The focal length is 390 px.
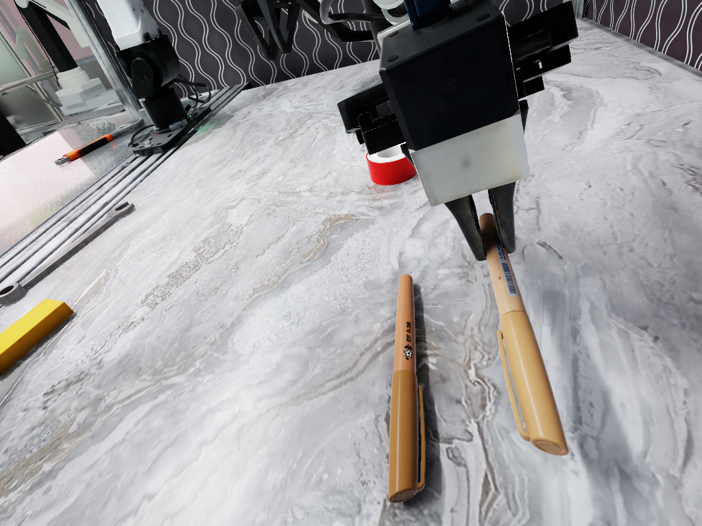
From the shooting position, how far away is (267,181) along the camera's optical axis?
45.7cm

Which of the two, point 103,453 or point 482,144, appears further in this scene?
point 103,453

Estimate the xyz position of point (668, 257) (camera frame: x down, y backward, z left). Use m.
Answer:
(-0.003, -0.231, -0.190)

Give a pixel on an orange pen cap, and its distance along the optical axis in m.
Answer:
(535, 374), 0.148 m

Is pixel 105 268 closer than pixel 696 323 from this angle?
No

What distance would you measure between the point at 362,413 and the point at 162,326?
0.177 metres

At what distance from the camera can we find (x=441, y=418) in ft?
0.611

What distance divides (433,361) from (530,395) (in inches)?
2.81

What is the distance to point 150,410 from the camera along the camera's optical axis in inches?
9.08

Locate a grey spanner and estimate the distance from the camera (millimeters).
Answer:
[16,292], 373 millimeters

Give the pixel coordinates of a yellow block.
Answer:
(20,340)

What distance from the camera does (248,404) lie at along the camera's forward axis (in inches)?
8.57

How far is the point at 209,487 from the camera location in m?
0.186

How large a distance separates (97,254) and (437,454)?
402mm

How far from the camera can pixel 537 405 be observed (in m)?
0.140

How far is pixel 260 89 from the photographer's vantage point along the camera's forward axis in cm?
86.7

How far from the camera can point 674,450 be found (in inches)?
6.06

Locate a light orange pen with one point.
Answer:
[503,289]

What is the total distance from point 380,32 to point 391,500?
17.0 centimetres

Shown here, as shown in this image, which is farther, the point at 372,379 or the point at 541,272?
the point at 541,272

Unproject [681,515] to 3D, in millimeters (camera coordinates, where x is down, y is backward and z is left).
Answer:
(91, -138, -119)
